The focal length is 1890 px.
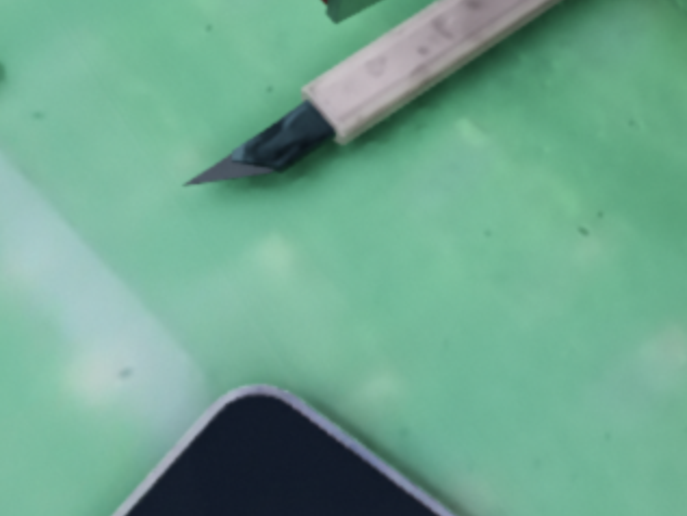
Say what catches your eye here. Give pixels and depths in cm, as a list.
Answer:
- pink utility knife (473, 22): 44.4 cm

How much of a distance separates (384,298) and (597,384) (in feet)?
0.17

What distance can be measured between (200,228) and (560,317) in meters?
0.08

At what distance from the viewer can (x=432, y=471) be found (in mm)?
406

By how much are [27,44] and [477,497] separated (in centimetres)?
15.5

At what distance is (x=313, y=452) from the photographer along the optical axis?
39.7 centimetres

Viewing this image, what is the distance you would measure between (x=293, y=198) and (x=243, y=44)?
4.4 centimetres

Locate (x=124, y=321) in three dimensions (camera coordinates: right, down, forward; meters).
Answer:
(-0.049, 0.014, 0.422)

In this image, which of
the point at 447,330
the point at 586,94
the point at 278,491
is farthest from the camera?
the point at 586,94

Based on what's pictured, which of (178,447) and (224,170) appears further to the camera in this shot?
(224,170)

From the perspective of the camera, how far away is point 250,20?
0.46 meters

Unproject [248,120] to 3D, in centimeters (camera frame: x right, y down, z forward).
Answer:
(-2.2, -3.2, 44.5)

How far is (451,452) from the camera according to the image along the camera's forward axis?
0.41 metres

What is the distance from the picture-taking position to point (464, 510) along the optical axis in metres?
0.40

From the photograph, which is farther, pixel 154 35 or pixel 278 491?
pixel 154 35

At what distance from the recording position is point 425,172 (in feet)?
1.44

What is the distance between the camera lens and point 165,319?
42.2 centimetres

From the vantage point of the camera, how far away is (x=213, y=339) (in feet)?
1.38
